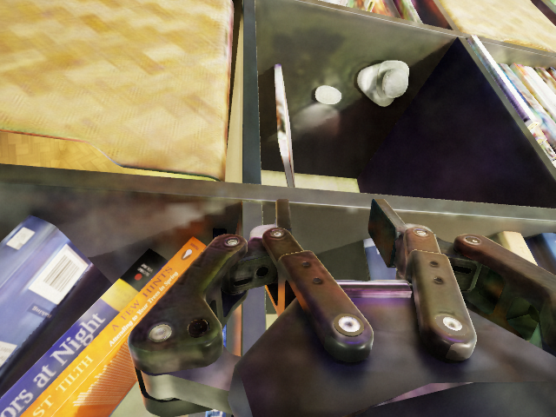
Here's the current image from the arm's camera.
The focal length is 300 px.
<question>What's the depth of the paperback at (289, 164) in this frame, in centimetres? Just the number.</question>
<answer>46.3</answer>
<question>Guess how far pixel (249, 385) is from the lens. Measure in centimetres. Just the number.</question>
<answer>6.7</answer>
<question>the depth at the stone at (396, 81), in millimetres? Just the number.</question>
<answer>501</answer>
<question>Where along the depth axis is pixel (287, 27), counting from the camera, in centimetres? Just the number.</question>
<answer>46.2</answer>
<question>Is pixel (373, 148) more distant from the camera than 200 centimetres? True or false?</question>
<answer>false</answer>
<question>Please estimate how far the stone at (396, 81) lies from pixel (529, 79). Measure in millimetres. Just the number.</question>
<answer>237</answer>
